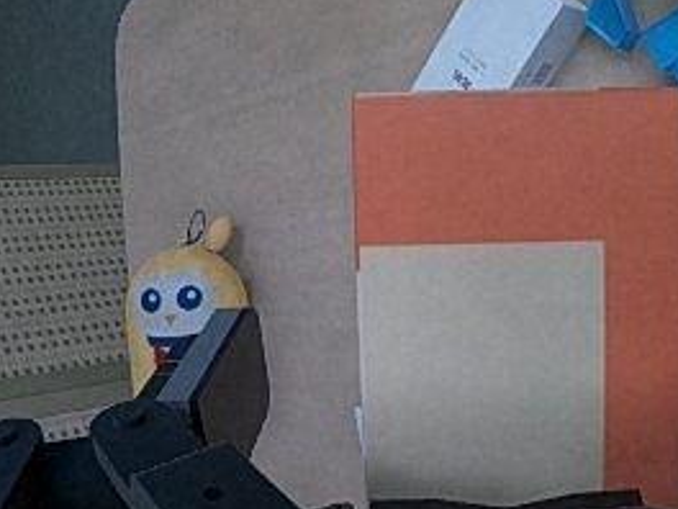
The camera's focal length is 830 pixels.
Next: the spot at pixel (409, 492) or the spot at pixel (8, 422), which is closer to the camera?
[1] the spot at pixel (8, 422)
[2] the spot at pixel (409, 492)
1
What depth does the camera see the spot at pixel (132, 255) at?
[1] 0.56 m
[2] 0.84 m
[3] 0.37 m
2
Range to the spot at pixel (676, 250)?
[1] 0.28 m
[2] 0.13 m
2
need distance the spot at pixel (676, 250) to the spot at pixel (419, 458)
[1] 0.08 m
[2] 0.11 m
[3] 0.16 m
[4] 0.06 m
4
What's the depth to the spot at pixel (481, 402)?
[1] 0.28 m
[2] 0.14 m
2
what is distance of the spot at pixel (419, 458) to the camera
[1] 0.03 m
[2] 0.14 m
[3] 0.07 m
2
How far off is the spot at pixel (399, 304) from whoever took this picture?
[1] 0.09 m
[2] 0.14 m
2
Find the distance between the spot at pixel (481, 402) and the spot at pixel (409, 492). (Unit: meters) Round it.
0.02 m
